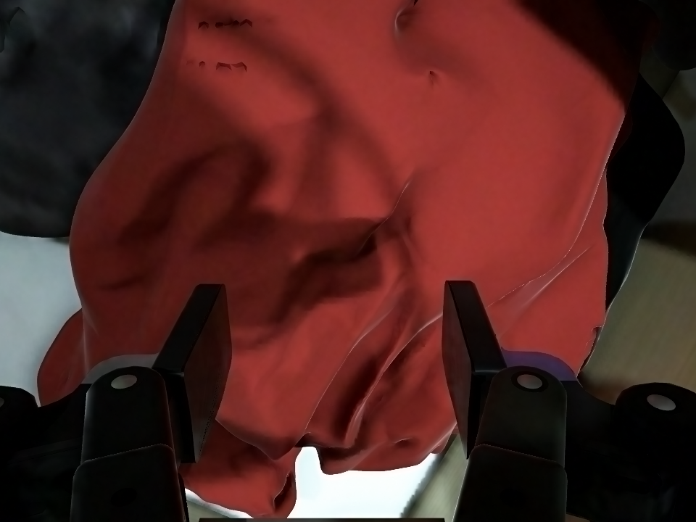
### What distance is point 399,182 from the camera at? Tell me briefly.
Its depth is about 7.4 in.

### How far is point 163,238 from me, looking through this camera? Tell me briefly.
That's 7.9 in.

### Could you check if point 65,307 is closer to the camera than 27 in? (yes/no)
yes

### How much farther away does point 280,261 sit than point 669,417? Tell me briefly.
4.1 in farther.

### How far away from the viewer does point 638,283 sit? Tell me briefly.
Its depth is about 12.7 in.

